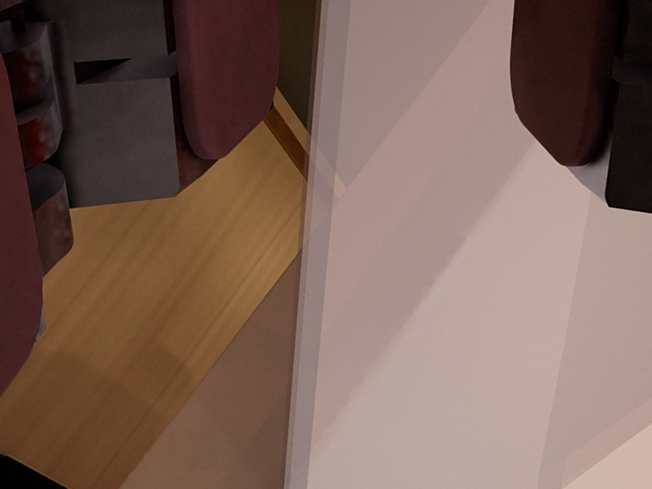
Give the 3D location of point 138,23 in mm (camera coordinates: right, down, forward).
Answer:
(-21, -25, 105)

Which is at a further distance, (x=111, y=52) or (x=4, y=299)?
(x=111, y=52)

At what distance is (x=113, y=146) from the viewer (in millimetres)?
110

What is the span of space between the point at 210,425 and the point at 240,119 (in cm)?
7.0

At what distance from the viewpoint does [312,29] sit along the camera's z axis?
0.899m

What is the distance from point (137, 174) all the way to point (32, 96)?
18 millimetres

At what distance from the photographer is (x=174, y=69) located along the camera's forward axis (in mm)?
111

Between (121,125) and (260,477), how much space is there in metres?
0.077

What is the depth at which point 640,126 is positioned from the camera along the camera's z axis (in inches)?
4.14

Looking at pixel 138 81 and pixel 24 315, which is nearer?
pixel 24 315

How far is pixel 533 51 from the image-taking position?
12.5cm

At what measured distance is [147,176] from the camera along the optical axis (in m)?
0.113

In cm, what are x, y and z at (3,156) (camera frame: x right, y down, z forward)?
(-2.5, -0.7, 7.3)

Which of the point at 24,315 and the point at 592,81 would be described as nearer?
the point at 24,315

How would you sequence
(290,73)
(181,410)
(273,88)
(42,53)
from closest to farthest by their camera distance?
(42,53) < (273,88) < (181,410) < (290,73)

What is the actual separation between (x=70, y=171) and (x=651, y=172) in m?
0.068

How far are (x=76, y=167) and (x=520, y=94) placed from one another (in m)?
0.062

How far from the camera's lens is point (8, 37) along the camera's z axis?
3.77 inches

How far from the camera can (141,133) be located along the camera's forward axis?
0.110 m

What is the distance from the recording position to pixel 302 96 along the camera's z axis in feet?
3.486

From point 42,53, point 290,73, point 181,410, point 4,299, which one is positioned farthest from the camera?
point 290,73

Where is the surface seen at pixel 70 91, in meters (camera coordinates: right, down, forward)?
(-0.029, -0.017, 0.106)
